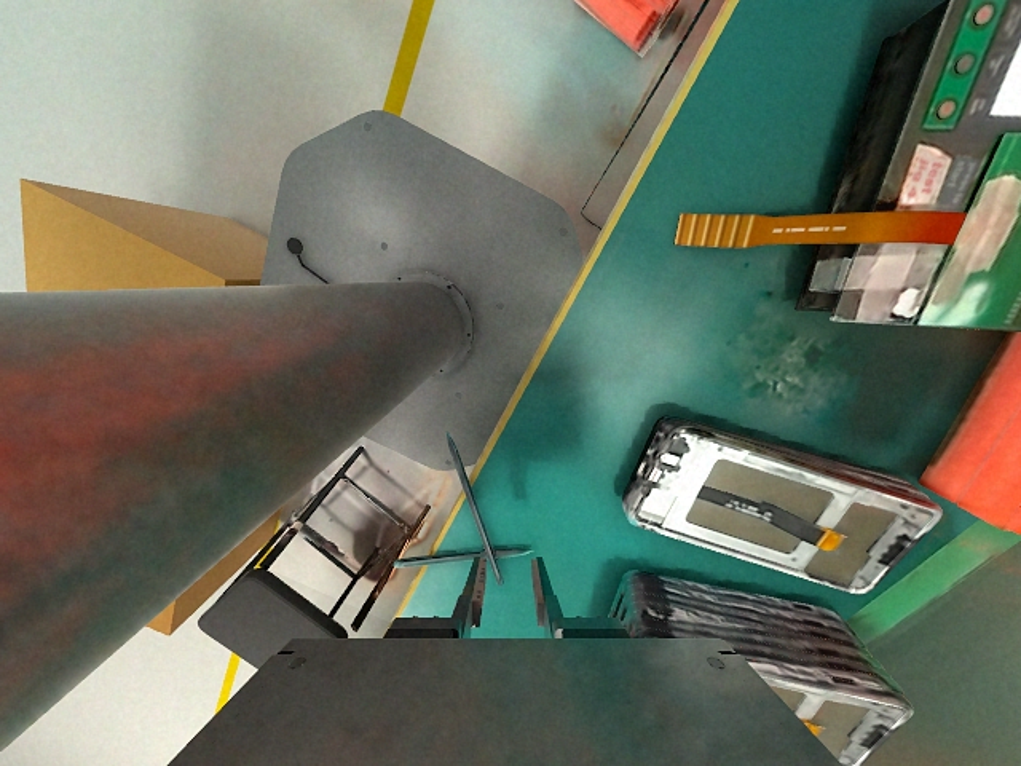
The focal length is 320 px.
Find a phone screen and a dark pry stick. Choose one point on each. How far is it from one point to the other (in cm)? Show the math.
Phone screen: pixel (776, 500), depth: about 19.3 cm
Dark pry stick: pixel (496, 570), depth: about 25.1 cm
Offset across the image: about 19.0 cm
Depth offset = 25.1 - 19.3 = 5.8 cm
Distance = sqrt(offset across the image^2 + depth offset^2) = sqrt(19.0^2 + 5.8^2) = 19.9 cm
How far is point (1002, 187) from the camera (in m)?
0.13
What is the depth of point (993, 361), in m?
0.18
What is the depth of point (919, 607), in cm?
23.4
